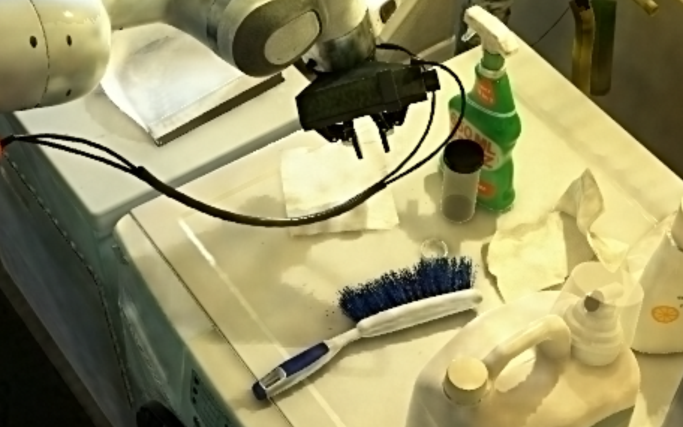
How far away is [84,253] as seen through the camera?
68.17 inches

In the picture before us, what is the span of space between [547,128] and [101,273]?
0.69 m

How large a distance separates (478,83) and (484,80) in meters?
0.02

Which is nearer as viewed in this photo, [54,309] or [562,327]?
[562,327]

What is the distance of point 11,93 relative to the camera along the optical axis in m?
0.99

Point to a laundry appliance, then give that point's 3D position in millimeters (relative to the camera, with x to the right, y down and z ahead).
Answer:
(81, 315), at (-456, 180, 2002)

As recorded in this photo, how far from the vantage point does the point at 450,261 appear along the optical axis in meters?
1.41

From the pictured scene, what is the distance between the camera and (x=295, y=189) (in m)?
1.48

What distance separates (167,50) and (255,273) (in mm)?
534

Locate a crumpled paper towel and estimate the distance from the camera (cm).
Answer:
[572,244], 142.2 cm

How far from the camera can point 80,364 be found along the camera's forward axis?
91.50 inches

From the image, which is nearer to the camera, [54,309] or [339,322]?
[339,322]

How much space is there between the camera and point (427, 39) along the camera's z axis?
1776 millimetres

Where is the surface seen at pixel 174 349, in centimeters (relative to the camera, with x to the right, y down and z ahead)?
(-20.2, 16.5, 136.9)

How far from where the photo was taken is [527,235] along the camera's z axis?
4.682 ft

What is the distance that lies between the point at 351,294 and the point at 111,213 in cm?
42.2

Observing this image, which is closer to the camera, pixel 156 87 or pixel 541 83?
pixel 541 83

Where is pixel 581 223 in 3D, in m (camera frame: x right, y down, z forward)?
(0.289, 0.012, 1.343)

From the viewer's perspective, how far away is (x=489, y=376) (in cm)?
101.9

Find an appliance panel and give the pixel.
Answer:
(167, 309)
